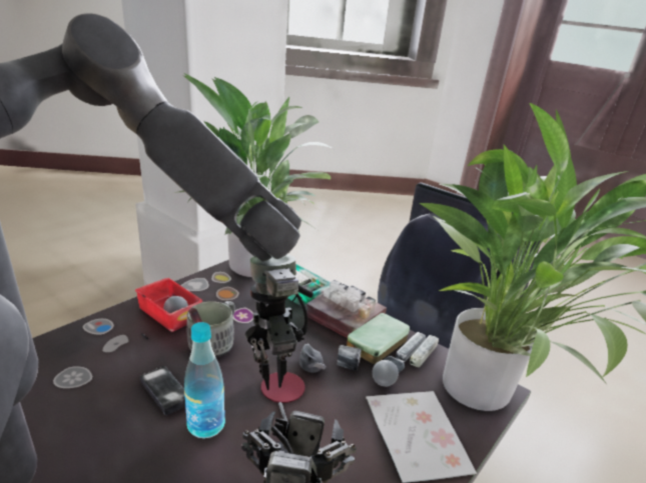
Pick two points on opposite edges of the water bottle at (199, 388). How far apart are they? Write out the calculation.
Physical span: about 6.4 cm
Opposite edges: (184, 390), (223, 387)
Span in pixels = sqrt((223 - 184)^2 + (390 - 387)^2) = 39 px
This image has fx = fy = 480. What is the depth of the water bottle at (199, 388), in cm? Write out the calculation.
Distance from the camera = focal length * physical span / span in pixels = 480 * 6.4 / 39 = 78.8 cm
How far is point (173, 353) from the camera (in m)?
1.063
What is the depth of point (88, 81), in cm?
69.4
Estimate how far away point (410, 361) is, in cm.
110.3
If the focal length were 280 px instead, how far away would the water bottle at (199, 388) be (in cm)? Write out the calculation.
Distance from the camera = focal length * physical span / span in pixels = 280 * 6.4 / 39 = 45.9 cm
